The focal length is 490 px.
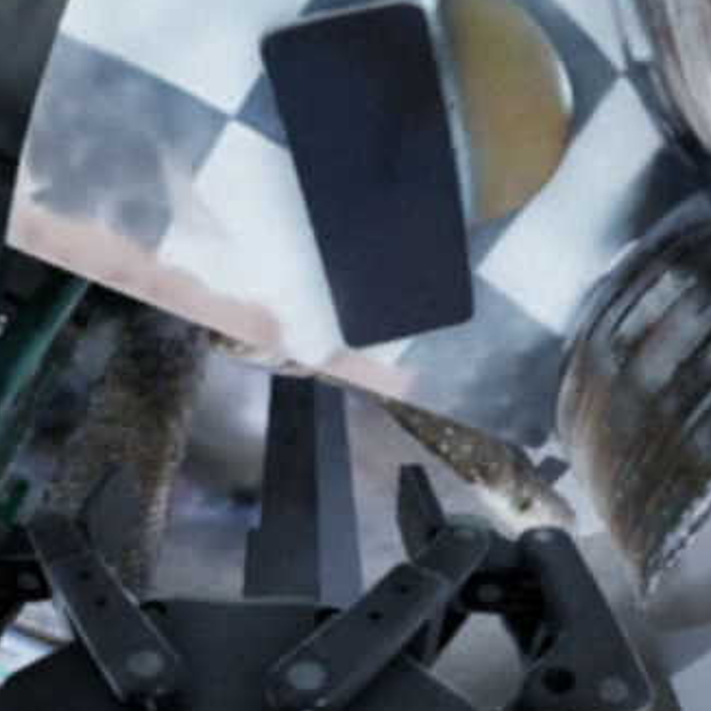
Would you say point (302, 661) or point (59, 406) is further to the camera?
point (59, 406)

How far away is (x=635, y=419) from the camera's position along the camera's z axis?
226 mm

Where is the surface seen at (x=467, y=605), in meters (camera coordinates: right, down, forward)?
(0.029, 0.061, 0.108)

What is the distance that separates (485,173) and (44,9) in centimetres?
102.3

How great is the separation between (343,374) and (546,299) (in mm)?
129

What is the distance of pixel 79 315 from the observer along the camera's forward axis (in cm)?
106.6

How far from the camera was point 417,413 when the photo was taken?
26.03 inches

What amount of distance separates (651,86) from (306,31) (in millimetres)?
180

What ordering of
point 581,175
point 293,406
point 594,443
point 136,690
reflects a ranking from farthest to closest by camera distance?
point 293,406 > point 594,443 > point 581,175 > point 136,690

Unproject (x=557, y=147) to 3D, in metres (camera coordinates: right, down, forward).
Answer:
(0.103, -0.100, 0.213)

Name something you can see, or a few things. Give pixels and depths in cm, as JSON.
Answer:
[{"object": "black phone", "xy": [343, 142], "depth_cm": 20.0}]

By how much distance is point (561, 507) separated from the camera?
0.67m

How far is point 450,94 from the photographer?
20.1 centimetres

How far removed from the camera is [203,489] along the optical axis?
1481 mm

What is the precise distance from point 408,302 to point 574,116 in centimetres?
13.2

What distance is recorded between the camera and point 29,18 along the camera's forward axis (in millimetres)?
670

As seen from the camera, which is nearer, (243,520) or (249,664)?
(249,664)

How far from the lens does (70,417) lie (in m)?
1.27
